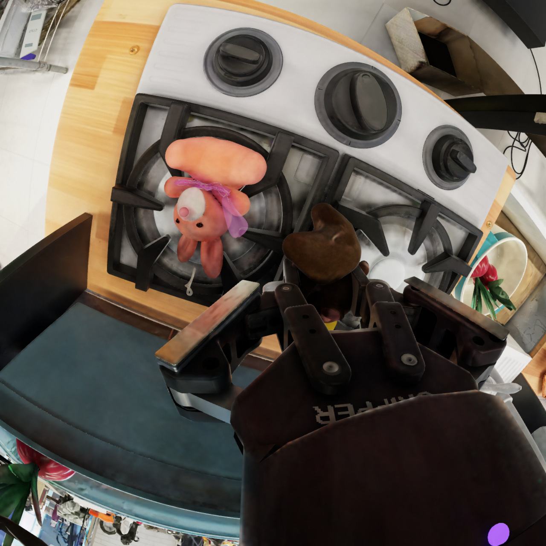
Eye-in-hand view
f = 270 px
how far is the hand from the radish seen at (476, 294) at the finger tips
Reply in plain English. From the fingertips, the distance to the radish seen at (476, 294) comes to 256 mm.
